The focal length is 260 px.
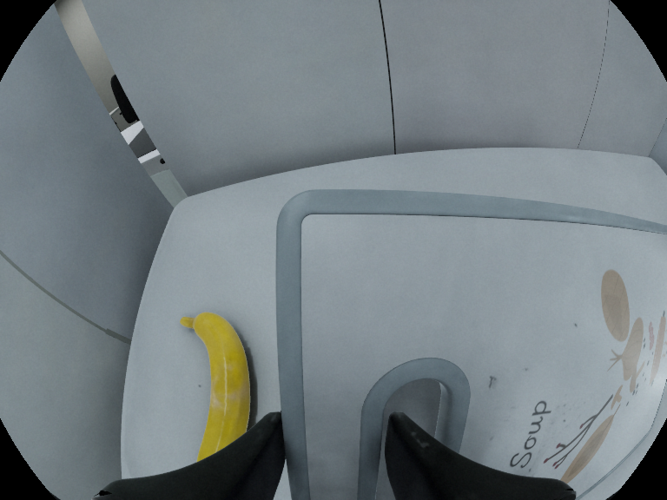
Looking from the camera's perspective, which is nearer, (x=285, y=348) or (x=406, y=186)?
(x=285, y=348)

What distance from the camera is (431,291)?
78 millimetres

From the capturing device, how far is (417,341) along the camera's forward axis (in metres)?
0.076

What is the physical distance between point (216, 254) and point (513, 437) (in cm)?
33.7

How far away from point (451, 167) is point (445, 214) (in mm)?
295

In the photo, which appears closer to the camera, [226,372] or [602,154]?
[226,372]

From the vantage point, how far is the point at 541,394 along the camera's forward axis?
7.4cm

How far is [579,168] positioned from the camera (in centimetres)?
28.5

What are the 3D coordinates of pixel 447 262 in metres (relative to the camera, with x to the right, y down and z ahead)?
(0.038, 0.004, 0.079)

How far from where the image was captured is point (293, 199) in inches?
3.16

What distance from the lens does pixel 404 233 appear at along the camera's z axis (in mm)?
80

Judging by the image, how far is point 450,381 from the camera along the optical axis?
0.074 meters

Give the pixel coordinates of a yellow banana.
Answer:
[233, 399]

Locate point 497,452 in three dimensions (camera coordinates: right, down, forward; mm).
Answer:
(71, 88, 71)

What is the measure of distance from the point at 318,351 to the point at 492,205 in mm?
79

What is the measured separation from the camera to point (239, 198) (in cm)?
36.2

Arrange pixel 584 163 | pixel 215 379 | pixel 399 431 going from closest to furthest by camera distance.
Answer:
pixel 399 431 → pixel 215 379 → pixel 584 163

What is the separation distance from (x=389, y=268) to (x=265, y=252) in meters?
0.237
